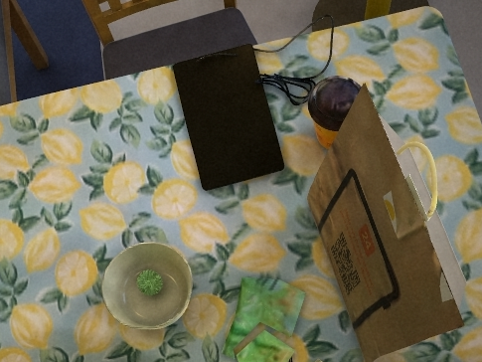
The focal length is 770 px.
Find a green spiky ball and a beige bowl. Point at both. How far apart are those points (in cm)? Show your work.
Green spiky ball: at (144, 279), depth ≈ 124.1 cm
Beige bowl: at (136, 313), depth ≈ 126.2 cm
Gap across the image ≈ 5.8 cm
Depth gap = 126.2 - 124.1 = 2.1 cm
Straight-line distance = sqrt(gap across the image^2 + depth gap^2) = sqrt(5.8^2 + 2.1^2) = 6.2 cm
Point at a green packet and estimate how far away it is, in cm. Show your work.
Pixel: (279, 304)
Opposite edges: (235, 313), (294, 329)
Apparent size = sqrt((294 - 235)^2 + (329 - 313)^2) = 61 px
Actual size ≈ 9.6 cm
Distance = focal length * actual size / apparent size = 770 * 9.6 / 61 = 121.2 cm
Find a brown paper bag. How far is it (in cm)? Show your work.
Pixel: (397, 263)
Opposite edges: (346, 114), (427, 338)
Apparent size = sqrt((427 - 346)^2 + (338 - 114)^2) = 238 px
Actual size ≈ 30.7 cm
Distance = focal length * actual size / apparent size = 770 * 30.7 / 238 = 99.3 cm
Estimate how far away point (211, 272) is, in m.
1.27
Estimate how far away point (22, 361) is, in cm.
127.5
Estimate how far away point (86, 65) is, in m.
2.33
